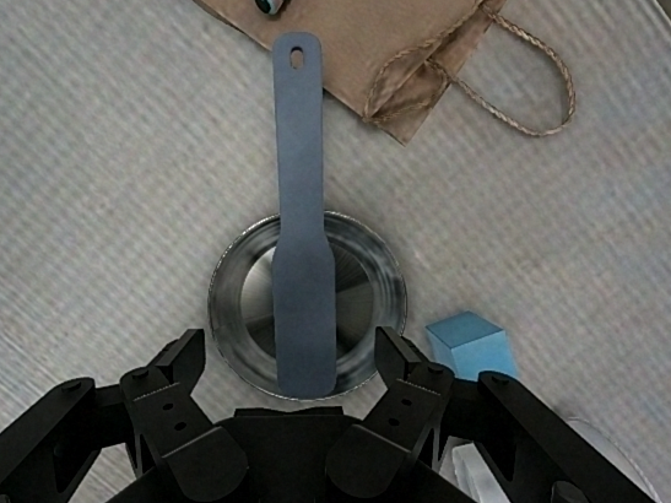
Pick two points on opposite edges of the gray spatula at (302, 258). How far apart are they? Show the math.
Actual size ≈ 20.3 cm
Opposite edges: (297, 31), (306, 397)
Size in pixels = √((306 - 297)² + (397 - 31)²) = 366 px
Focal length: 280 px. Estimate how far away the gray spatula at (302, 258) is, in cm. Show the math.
Distance from the camera = focal length × actual size / size in pixels = 280 × 20.3 / 366 = 15.5 cm
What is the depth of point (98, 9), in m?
0.178
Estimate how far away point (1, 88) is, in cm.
18.3
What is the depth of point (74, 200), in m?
0.193
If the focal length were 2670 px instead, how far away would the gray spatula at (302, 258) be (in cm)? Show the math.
Distance from the camera = focal length × actual size / size in pixels = 2670 × 20.3 / 366 = 148.1 cm
